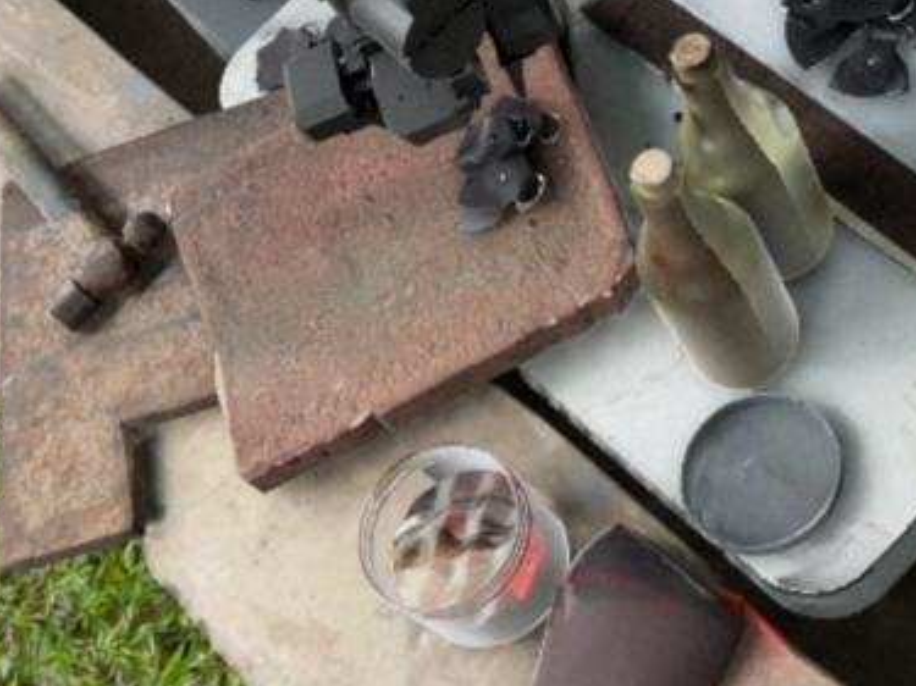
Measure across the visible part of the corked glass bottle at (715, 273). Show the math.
Actual size ≈ 7.6 cm
Endpoints: (654, 303), (764, 249)
Size in the image = √((764 - 654)² + (303 - 249)²) = 123 px
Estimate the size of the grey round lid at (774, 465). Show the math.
Actual size ≈ 11.0 cm
Endpoints: (691, 521), (830, 429)
Size in the image = √((830 - 691)² + (521 - 429)²) = 167 px
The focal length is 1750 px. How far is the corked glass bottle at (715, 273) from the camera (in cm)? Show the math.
Depth = focal length × actual size / size in the image = 1750 × 7.6 / 123 = 108.1 cm
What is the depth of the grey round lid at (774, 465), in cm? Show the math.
Depth = focal length × actual size / size in the image = 1750 × 11.0 / 167 = 115.3 cm
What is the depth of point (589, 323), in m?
1.206
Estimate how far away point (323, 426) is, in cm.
121.0
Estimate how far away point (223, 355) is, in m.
1.261
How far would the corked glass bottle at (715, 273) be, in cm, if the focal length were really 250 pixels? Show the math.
Depth = focal length × actual size / size in the image = 250 × 7.6 / 123 = 15.4 cm
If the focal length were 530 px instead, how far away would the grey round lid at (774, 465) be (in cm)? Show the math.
Depth = focal length × actual size / size in the image = 530 × 11.0 / 167 = 34.9 cm
